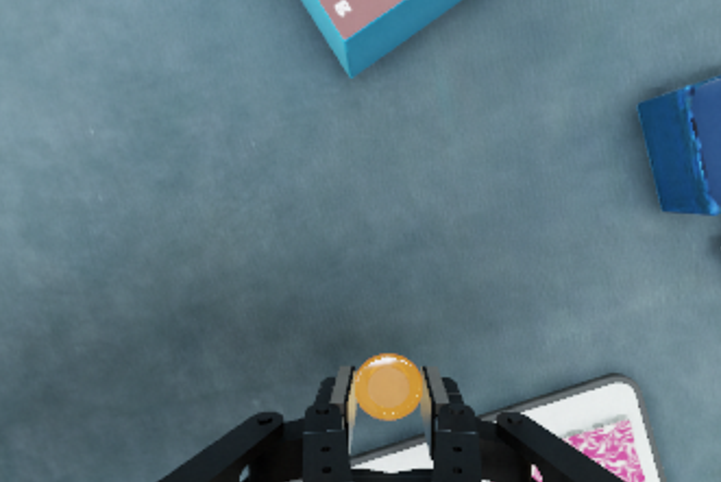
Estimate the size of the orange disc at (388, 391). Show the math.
True span ≈ 3.0 cm
Endpoints: (388, 353), (388, 420)
Span in the image = 420 - 353 = 67 px
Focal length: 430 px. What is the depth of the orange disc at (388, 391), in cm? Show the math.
Depth = focal length * true span / span in the image = 430 * 3.0 / 67 = 19.3 cm
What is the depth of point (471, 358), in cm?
25.3
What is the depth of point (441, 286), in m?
0.248
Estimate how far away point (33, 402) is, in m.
0.255
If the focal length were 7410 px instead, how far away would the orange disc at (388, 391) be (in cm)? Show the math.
Depth = focal length * true span / span in the image = 7410 * 3.0 / 67 = 331.8 cm
